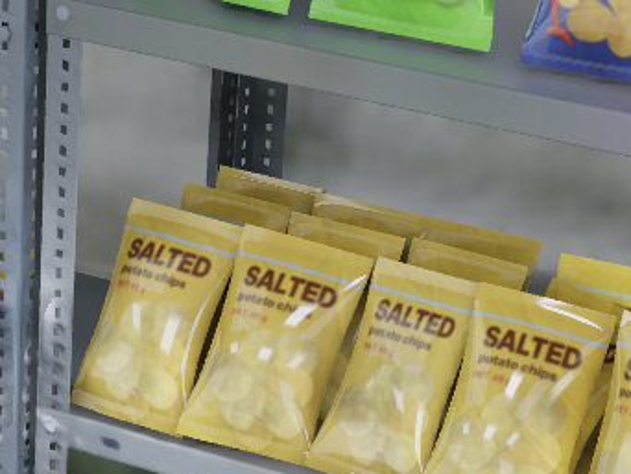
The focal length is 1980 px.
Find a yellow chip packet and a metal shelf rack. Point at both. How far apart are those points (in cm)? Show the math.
Yellow chip packet: at (513, 336), depth ≈ 167.2 cm
Metal shelf rack: at (47, 362), depth ≈ 178.5 cm
Difference in the image plane ≈ 41.9 cm
Depth difference = 178.5 − 167.2 = 11.3 cm
Total distance = √(difference in the image plane² + depth difference²) = √(41.9² + 11.3²) = 43.4 cm
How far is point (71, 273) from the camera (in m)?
1.74
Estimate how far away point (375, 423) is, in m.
1.70
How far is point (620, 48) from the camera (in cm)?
155.2
